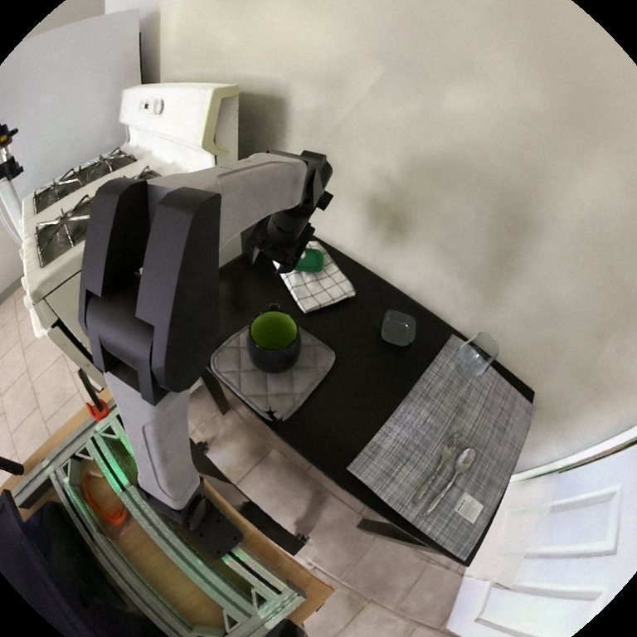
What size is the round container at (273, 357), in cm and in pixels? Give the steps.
Actual span ≈ 11.4 cm
Edge pixels: (252, 320), (295, 363)
Apparent span = √((295 - 252)² + (363 - 320)²) = 61 px
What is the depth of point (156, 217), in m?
0.121
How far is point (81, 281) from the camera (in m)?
0.139
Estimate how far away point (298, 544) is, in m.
0.798
